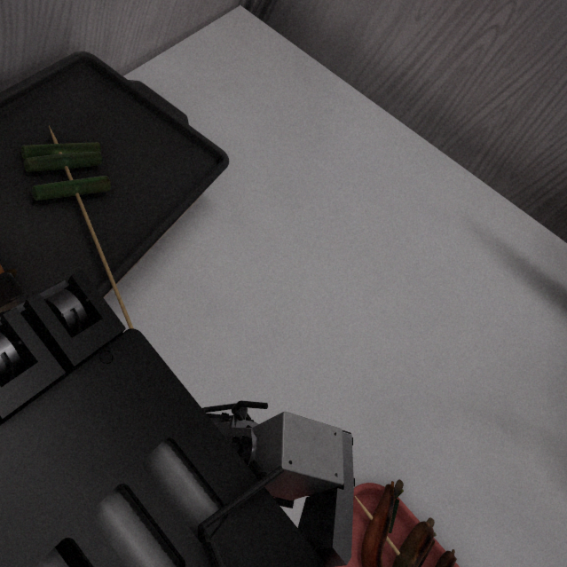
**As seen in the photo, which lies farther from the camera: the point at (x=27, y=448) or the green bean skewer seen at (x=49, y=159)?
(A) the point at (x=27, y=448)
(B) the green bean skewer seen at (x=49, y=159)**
(B) the green bean skewer seen at (x=49, y=159)

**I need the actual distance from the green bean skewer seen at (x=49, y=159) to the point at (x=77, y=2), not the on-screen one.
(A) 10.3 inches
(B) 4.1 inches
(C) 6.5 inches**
(C) 6.5 inches

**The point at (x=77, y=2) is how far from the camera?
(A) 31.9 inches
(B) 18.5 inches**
(B) 18.5 inches

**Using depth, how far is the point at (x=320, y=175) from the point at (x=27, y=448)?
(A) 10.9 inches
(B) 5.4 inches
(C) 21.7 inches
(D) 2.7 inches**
(C) 21.7 inches

